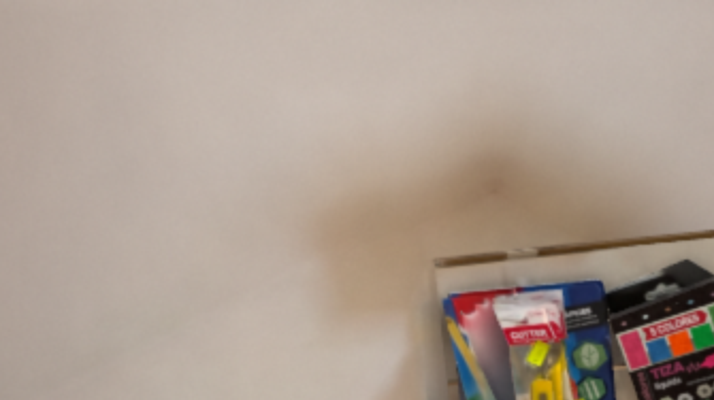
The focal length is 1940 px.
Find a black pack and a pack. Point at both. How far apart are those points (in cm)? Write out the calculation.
Black pack: pixel (678, 273), depth: about 161.4 cm
Pack: pixel (476, 390), depth: about 161.7 cm
Gap in the image plane: about 19.5 cm
Depth gap = 161.7 - 161.4 = 0.3 cm
Distance = sqrt(gap in the image plane^2 + depth gap^2) = sqrt(19.5^2 + 0.3^2) = 19.5 cm
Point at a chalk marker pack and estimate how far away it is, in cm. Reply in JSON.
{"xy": [678, 360], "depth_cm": 161.1}
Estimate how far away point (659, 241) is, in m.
1.62
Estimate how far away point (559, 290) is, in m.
1.60
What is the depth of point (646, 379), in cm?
161.8
